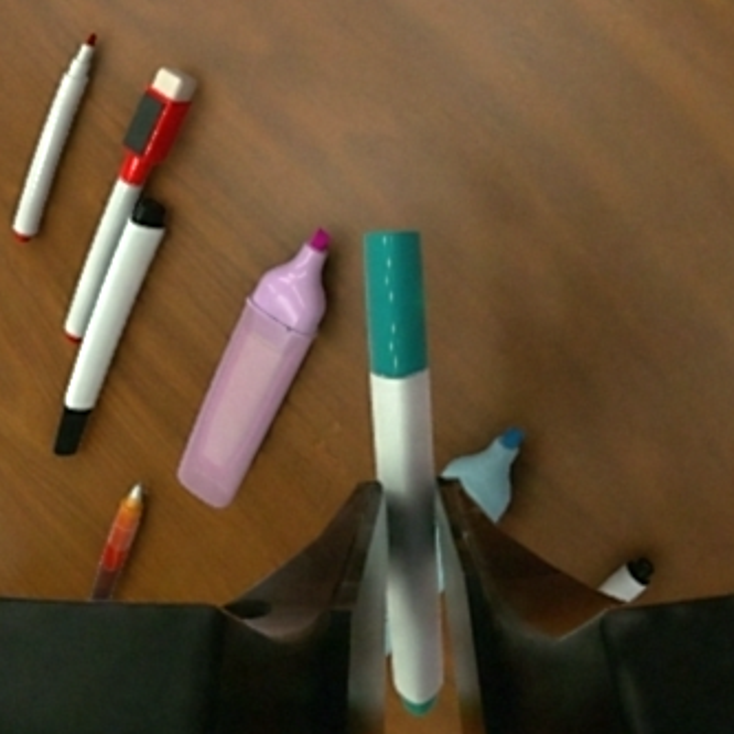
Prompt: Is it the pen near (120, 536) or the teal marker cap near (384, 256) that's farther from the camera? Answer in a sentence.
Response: It's the pen.

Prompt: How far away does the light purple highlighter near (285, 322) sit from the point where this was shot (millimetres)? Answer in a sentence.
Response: I'd say 188 mm.

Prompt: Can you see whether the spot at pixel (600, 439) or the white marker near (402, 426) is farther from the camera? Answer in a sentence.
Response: My answer is the spot at pixel (600, 439).

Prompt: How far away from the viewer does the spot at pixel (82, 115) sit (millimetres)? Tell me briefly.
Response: Roughly 211 mm from the viewpoint.

